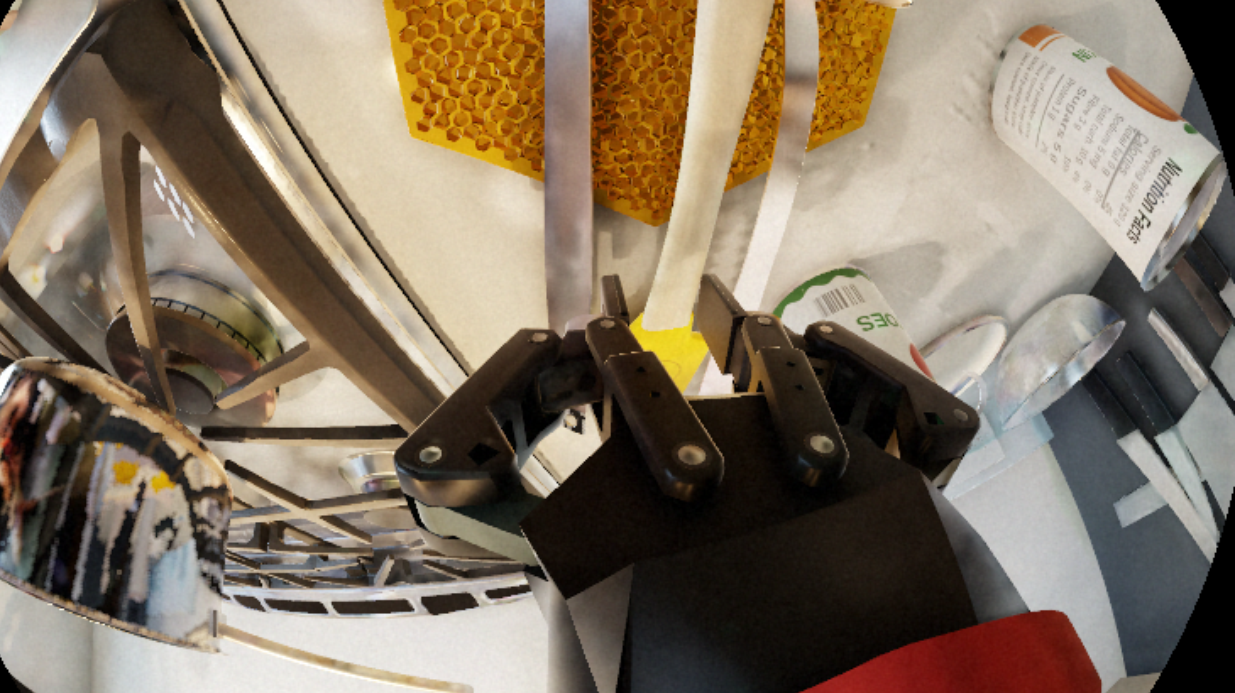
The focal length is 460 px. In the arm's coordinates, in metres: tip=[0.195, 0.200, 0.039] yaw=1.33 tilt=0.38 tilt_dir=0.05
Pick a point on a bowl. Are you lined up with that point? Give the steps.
Bowl: pixel (1095, 327)
Spot straight below the gripper: (654, 288)
Error right in the image ≈ 0.442 m
Error up in the image ≈ -0.047 m
Image right, in the arm's axes = (cos(yaw), sin(yaw)) = (cos(1.33), sin(1.33)) = (0.238, 0.971)
Image up, in the arm's axes = (-sin(yaw), cos(yaw)) = (-0.971, 0.238)
Move = error right × image right + error up × image up = 0.442 × (0.238, 0.971) + (-0.047) × (-0.971, 0.238) = (0.151, 0.418) m
New position = tip + move = (0.195, 0.200) + (0.151, 0.418) = (0.346, 0.618) m
Length of the move = √(0.151² + 0.418²) = 0.444 m
Lined up (within 0.02 m)? 0.444 ≥ 0.02, so no
